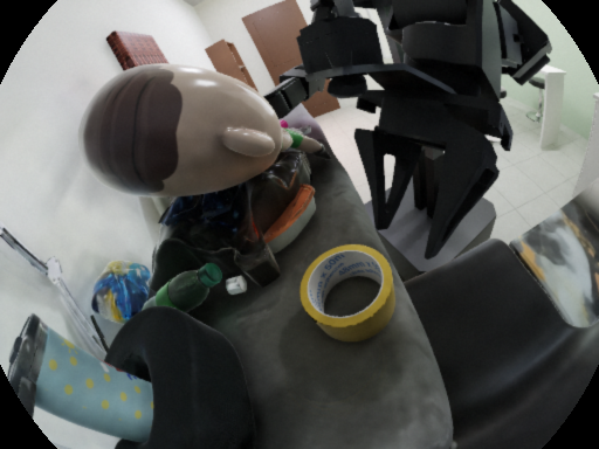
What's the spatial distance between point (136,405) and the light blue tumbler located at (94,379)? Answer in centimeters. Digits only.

5.6

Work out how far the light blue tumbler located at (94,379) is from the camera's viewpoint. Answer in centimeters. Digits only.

11.8

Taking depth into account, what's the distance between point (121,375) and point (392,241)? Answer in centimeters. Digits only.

109.6

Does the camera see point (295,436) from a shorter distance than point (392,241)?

yep

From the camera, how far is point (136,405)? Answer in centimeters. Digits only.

14.3

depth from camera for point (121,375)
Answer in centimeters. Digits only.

15.8

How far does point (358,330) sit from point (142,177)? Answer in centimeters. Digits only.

27.8

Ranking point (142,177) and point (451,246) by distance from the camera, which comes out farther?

point (451,246)

